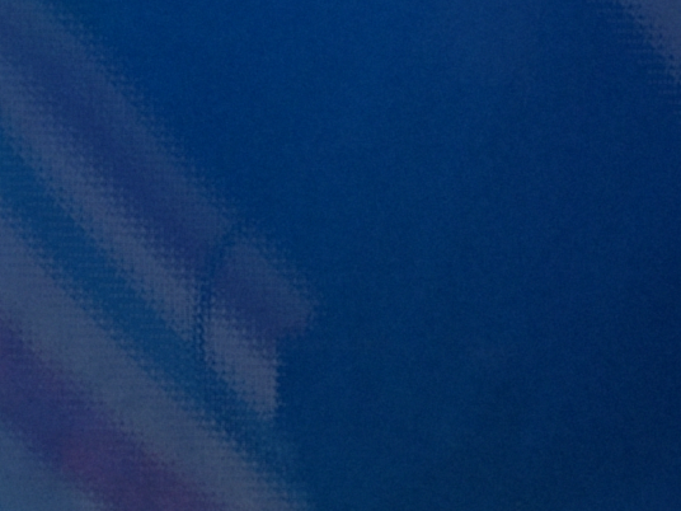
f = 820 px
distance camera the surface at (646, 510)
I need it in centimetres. ~17.9 centimetres
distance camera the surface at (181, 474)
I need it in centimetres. ~18.5 centimetres
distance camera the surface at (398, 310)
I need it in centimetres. ~16.5 centimetres
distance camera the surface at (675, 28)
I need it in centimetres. ~14.0 centimetres
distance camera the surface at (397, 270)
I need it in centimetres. ~16.2 centimetres
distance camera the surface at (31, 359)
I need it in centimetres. ~17.7 centimetres
